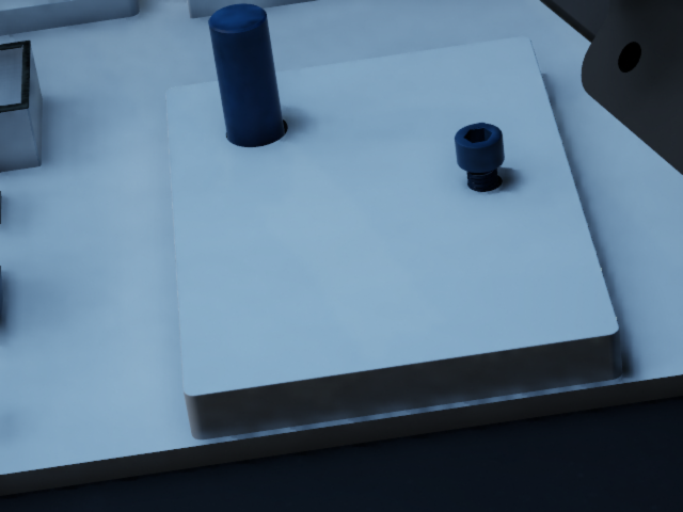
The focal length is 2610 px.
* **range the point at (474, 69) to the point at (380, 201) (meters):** 0.070
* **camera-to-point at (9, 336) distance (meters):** 0.679
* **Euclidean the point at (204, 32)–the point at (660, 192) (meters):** 0.173
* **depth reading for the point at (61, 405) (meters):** 0.651
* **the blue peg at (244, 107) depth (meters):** 0.711
